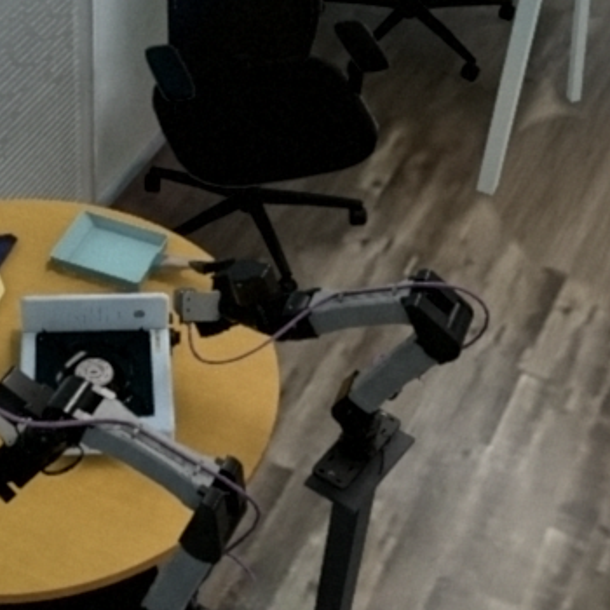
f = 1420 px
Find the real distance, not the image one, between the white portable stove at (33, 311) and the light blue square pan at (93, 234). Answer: 0.41 m
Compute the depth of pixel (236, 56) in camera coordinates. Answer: 3.83 m
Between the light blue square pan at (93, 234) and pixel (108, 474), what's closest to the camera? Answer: Pixel (108, 474)
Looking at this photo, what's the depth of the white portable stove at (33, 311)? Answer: 2.56 m
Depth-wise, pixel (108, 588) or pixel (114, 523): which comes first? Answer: Pixel (114, 523)
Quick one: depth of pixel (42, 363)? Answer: 2.55 m
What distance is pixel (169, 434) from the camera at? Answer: 2.47 m
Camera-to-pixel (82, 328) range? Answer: 2.61 m
